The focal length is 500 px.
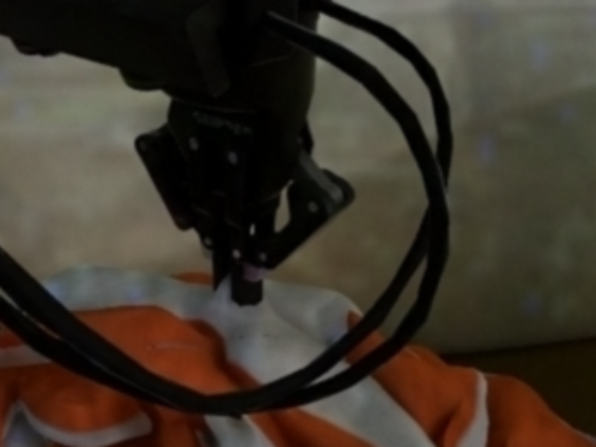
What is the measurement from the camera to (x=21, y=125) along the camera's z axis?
0.39 metres

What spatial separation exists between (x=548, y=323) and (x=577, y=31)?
309 millimetres

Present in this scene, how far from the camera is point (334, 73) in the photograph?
1.430 ft

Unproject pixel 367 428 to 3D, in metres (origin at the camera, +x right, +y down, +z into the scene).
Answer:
(0.035, 0.103, 0.240)

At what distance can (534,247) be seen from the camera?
51.7cm

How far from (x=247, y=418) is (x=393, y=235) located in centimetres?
28.6

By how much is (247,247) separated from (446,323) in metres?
0.35

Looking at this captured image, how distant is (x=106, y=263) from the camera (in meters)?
0.43

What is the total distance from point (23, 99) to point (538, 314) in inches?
21.65

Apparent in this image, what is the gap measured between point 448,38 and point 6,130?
1.239ft

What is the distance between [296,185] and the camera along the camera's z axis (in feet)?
0.74

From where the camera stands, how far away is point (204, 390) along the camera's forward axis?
9.41 inches

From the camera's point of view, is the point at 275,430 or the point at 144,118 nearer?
the point at 275,430

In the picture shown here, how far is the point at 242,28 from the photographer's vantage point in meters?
0.12

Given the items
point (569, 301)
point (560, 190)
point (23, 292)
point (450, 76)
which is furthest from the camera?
point (569, 301)

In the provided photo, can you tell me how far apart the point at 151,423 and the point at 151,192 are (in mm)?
207

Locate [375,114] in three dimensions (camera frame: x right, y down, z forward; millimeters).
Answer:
(69, -95, 447)

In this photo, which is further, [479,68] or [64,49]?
[479,68]

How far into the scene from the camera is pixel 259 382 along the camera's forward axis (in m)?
0.24

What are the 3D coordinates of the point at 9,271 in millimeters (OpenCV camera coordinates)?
(-46, 8, 79)

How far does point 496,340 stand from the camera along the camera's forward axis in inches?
22.31

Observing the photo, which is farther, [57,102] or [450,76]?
[450,76]

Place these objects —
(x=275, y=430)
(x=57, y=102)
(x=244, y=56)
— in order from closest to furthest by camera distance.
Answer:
(x=244, y=56) → (x=275, y=430) → (x=57, y=102)
